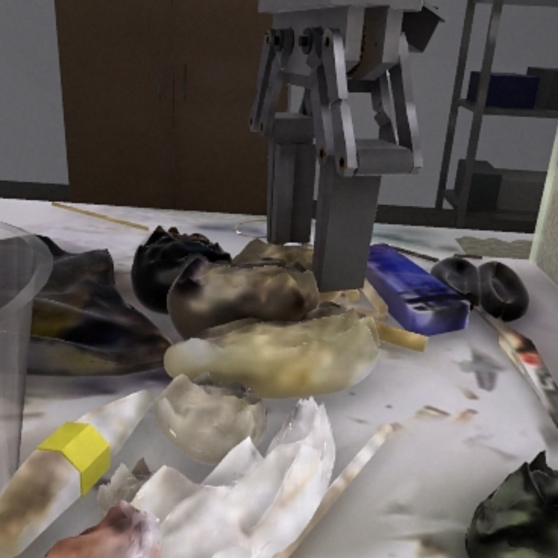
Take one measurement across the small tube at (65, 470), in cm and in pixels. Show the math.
Actual size ≈ 2.0 cm
Edges: (39, 444), (87, 492)
Apparent size = sqrt((87 - 39)^2 + (492 - 444)^2) = 68 px
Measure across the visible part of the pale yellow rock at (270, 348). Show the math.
Actual size ≈ 3.0 cm
Edges: (264, 320), (281, 398)
Apparent size = sqrt((281 - 264)^2 + (398 - 320)^2) = 80 px
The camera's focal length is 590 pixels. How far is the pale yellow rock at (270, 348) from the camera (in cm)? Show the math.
Distance from the camera = focal length * actual size / apparent size = 590 * 3.0 / 80 = 22.1 cm
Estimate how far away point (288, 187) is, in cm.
31.7
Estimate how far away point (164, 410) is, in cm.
19.1
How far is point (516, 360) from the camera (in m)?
0.255
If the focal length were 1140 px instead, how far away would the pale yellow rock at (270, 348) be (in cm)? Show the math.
Distance from the camera = focal length * actual size / apparent size = 1140 * 3.0 / 80 = 42.8 cm
